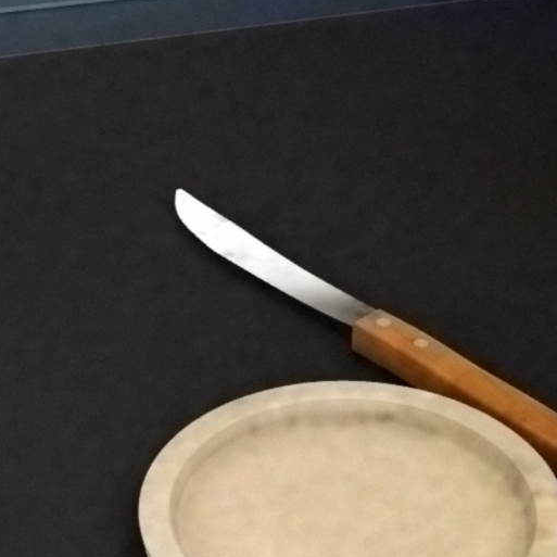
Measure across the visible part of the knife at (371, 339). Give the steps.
Real size ≈ 1.7 cm
Endpoints: (362, 356), (388, 313)
Size in pixels = √((388 - 362)² + (356 - 313)²) = 50 px
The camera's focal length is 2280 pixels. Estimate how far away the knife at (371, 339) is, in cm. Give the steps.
Depth = focal length · real size / size in pixels = 2280 · 1.7 / 50 = 77.5 cm
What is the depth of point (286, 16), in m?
1.021
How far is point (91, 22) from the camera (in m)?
1.008
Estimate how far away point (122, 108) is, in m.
0.912
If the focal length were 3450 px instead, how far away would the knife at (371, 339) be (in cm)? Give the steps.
Depth = focal length · real size / size in pixels = 3450 · 1.7 / 50 = 117.3 cm
